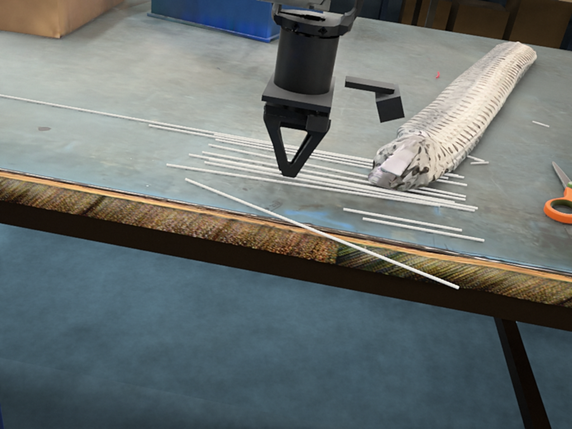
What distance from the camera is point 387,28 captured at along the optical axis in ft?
4.994

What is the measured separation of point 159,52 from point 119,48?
71 millimetres

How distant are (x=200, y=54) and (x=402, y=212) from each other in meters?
0.607

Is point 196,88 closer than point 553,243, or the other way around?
point 553,243

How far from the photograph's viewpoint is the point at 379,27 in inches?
59.83

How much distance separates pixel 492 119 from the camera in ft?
3.085

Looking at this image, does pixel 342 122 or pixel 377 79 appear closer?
pixel 342 122

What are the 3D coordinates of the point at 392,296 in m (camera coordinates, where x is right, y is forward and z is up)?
(0.108, 0.576, -0.083)

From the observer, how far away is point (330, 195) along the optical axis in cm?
62.4

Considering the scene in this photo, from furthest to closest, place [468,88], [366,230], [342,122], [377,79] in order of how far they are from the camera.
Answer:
[377,79] → [468,88] → [342,122] → [366,230]

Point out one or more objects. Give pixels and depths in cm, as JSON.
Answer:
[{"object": "long white tube", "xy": [367, 251], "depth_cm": 52.9}, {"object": "orange scissors", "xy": [567, 197], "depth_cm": 67.9}]

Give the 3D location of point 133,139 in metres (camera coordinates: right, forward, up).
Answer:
(-0.184, 0.685, 0.090)

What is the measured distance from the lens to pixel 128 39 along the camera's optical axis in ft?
3.563

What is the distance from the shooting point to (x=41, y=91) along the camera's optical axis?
0.787 meters

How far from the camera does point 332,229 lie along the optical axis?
0.560 meters

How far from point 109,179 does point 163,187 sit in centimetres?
5.8

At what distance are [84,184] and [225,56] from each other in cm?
56.9

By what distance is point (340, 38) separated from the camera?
133.5 centimetres
